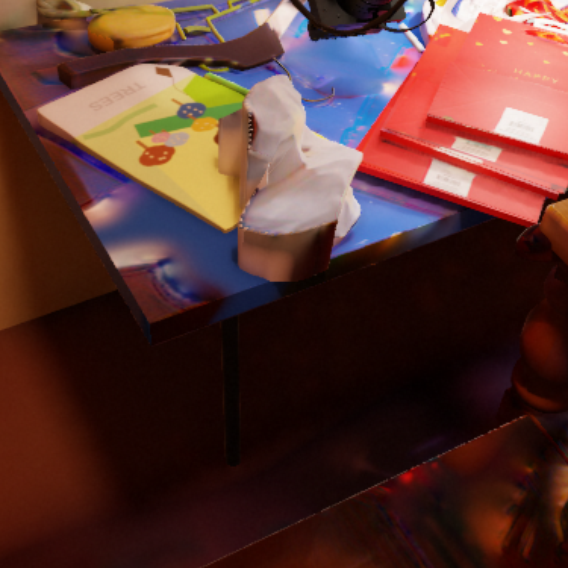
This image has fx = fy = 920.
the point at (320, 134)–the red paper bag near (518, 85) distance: 8.9 inches
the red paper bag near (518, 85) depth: 38.9 inches
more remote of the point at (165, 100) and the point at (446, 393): the point at (446, 393)
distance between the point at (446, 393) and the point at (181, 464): 15.9 inches
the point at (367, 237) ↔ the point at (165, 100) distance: 11.2 inches
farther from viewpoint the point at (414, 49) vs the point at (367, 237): the point at (414, 49)
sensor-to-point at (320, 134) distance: 39.5 inches
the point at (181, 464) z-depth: 50.6 inches
